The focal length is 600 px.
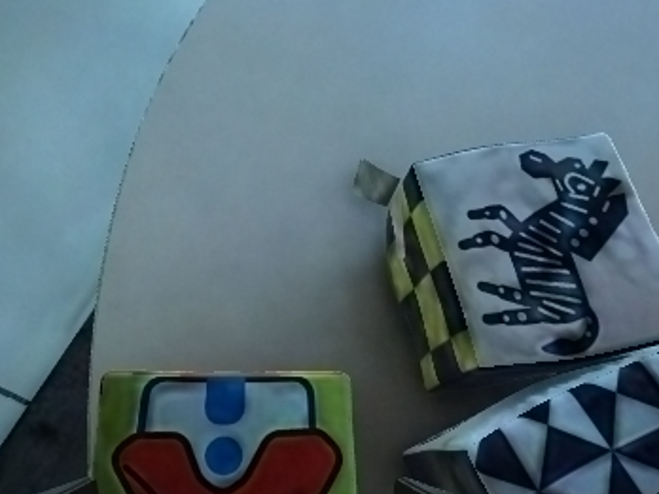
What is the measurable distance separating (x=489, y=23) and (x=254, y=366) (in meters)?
0.24

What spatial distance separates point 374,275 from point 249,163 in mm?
86

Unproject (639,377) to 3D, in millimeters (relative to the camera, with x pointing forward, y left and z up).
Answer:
(202, -92, -39)

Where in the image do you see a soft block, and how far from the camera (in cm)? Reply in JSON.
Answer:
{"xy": [497, 294], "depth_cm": 21.1}

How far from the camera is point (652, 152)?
0.34m

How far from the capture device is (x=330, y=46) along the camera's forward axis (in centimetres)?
34.9

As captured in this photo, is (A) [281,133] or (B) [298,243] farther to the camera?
(A) [281,133]

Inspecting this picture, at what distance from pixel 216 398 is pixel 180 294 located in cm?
10.5

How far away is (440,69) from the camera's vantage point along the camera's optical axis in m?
0.35

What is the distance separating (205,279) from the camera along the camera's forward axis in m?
0.28

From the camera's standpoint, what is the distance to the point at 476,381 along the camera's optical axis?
229mm

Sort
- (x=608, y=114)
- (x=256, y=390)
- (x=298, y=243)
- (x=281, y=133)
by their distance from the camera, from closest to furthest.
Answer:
1. (x=256, y=390)
2. (x=298, y=243)
3. (x=281, y=133)
4. (x=608, y=114)

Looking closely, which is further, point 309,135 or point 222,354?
point 309,135

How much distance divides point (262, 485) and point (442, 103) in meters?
0.24

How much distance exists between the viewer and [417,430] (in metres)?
0.27

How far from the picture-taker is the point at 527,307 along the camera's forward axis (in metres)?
0.21

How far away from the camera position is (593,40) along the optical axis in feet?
1.22

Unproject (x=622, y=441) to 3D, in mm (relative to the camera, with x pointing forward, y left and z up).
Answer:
(194, -83, -56)
